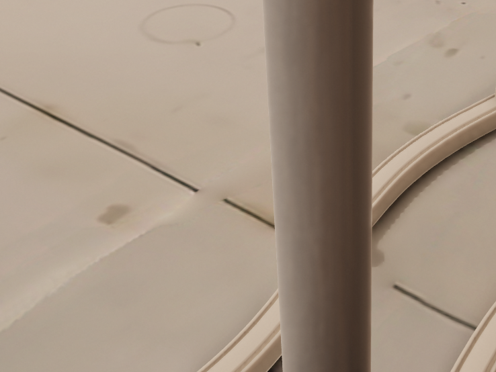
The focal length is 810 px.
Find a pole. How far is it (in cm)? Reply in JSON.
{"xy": [314, 309], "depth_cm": 8.8}
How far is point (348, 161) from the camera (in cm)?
8.1
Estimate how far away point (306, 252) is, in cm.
8.5
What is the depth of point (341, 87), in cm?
7.7
